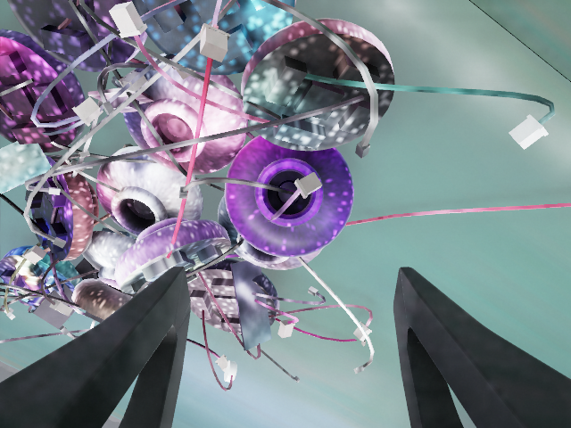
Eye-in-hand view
Seen from the camera, the point at x=90, y=110 lies at a depth of 134 mm.
Comparing the point at x=505, y=410 and the point at x=337, y=132, the more distant object is the point at x=337, y=132.
The nearer to the camera, of the point at x=45, y=309 and the point at x=356, y=105, is the point at x=356, y=105.
Ranking the point at x=63, y=15 and the point at x=365, y=138 by depth, the farther comes out as the point at x=63, y=15.
A string stretched from the point at x=90, y=110 to the point at x=365, y=138 would measure 87 mm.
